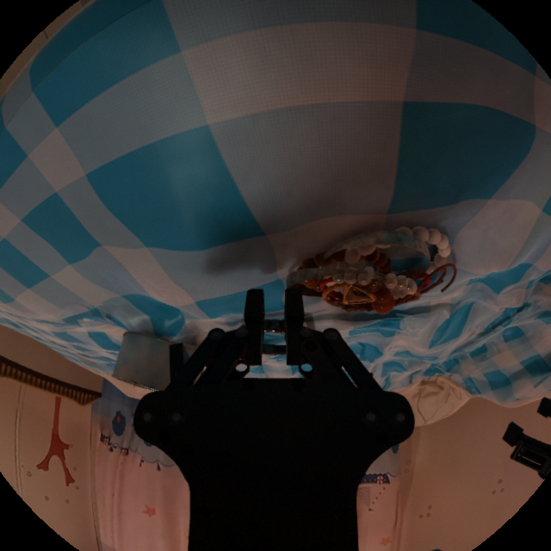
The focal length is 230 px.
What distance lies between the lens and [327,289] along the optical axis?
14.0 cm

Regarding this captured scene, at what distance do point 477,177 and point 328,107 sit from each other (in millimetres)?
71

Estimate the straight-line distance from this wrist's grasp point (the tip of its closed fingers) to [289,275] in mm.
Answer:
20

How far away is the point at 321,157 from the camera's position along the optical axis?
66 millimetres

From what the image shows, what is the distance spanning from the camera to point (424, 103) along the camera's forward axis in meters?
0.045

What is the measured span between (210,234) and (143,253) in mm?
44

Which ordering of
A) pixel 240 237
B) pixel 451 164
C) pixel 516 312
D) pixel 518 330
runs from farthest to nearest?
pixel 518 330 > pixel 516 312 > pixel 240 237 > pixel 451 164

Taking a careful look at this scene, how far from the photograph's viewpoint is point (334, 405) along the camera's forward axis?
62 millimetres

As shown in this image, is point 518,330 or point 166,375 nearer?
point 166,375

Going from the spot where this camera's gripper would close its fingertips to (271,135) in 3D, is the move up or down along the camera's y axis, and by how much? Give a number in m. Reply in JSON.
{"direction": "up", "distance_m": 0.055}

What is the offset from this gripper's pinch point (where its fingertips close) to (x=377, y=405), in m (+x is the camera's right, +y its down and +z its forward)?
(0.033, 0.027, -0.056)

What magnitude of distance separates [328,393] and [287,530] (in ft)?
0.145

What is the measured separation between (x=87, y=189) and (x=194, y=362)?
83mm

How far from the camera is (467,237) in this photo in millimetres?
106

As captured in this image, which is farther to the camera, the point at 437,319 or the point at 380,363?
the point at 380,363

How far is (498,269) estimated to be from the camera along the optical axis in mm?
107

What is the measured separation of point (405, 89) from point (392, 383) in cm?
58.7

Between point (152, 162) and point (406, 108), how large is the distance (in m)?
0.080

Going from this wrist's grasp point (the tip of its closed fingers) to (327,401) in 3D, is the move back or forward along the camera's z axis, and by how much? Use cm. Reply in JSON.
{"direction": "back", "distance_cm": 5.4}

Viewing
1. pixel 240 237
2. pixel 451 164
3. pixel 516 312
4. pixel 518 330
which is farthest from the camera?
pixel 518 330

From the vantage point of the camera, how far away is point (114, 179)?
67 millimetres

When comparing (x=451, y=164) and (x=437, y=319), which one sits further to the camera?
(x=437, y=319)

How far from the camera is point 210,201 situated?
0.078 m

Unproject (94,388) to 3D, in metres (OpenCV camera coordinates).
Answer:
(-1.250, 0.781, 1.130)

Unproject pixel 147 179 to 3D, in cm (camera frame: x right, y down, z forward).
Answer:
(-4.5, -3.4, 6.9)

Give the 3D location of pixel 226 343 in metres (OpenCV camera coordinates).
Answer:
(-0.020, 0.027, 0.090)

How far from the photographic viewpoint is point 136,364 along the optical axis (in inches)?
6.96
